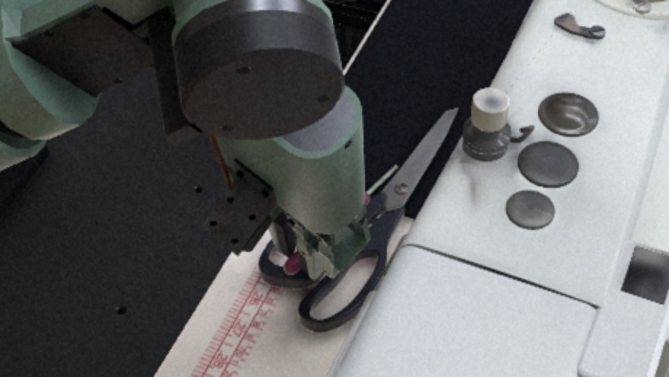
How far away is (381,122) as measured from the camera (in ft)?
2.83

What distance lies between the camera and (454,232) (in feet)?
1.70

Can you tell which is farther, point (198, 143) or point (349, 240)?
point (198, 143)

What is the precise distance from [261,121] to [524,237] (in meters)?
0.16

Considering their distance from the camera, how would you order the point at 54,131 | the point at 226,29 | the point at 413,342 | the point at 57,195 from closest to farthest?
1. the point at 226,29
2. the point at 54,131
3. the point at 413,342
4. the point at 57,195

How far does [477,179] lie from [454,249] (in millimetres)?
43

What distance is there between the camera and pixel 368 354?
0.48 meters

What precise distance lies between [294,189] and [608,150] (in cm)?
15.7

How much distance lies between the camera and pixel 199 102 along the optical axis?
15.35 inches

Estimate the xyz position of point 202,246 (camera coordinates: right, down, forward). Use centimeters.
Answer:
(-15.0, 6.7, 133.3)

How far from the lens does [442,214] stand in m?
0.53

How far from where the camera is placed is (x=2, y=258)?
4.347 feet

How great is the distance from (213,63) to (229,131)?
0.135 ft

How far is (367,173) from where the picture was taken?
2.720 ft

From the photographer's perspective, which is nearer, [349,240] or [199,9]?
[199,9]

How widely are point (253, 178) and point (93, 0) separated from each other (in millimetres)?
208

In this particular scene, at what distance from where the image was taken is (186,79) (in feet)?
1.26

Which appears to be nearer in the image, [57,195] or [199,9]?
[199,9]

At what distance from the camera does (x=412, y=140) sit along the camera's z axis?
85.1 centimetres

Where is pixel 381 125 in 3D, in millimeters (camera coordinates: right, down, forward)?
(35, -46, 860)

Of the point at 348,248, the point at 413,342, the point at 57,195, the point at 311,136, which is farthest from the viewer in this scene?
the point at 57,195

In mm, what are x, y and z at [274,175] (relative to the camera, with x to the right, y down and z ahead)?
(-31, -7, 591)

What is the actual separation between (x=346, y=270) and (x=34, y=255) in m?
0.66
